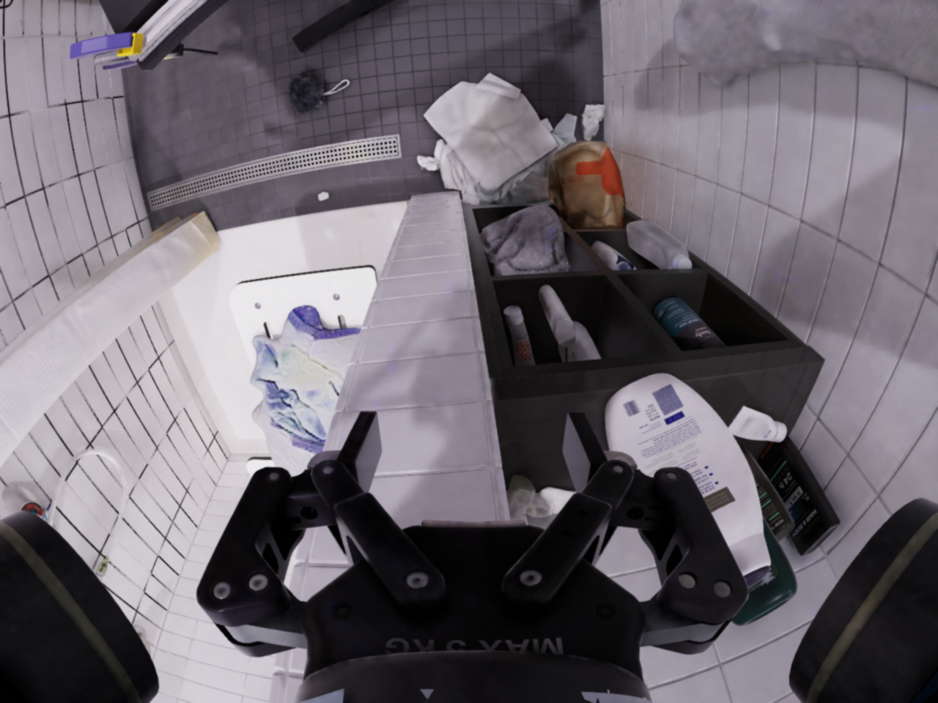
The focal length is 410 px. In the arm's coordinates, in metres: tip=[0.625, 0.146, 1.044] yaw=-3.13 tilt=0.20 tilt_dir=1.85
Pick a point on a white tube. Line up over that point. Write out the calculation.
White tube: pixel (756, 423)
Spot straight below the gripper: (449, 158)
Gap right in the picture ≈ 0.372 m
Gap up in the picture ≈ -0.182 m
Picture right, in the arm's axes = (cos(yaw), sin(yaw)) = (cos(-3.13), sin(-3.13)) = (-1.000, -0.012)
Picture up, in the arm's axes = (-sin(yaw), cos(yaw)) = (0.012, -1.000)
Move = gap right × picture right + gap up × picture up = 0.372 × (-1.000, -0.012) + (-0.182) × (0.012, -1.000) = (-0.374, 0.178) m
New position = tip + move = (0.625, 0.146) + (-0.374, 0.178) = (0.251, 0.324) m
Distance to move = √((-0.374)² + 0.178²) = 0.414 m
Lined up to begin with (within 0.02 m)? 0.414 ≥ 0.02, so no
